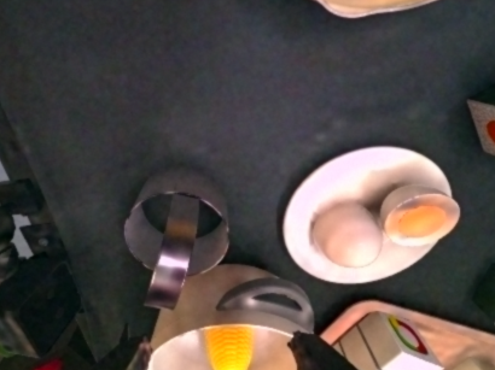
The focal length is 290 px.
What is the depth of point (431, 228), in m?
0.16
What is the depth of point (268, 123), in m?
0.17
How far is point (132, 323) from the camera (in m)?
0.24
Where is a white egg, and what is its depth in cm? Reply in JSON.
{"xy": [356, 227], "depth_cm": 16.6}
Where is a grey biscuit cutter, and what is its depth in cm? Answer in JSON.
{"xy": [162, 256], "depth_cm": 12.0}
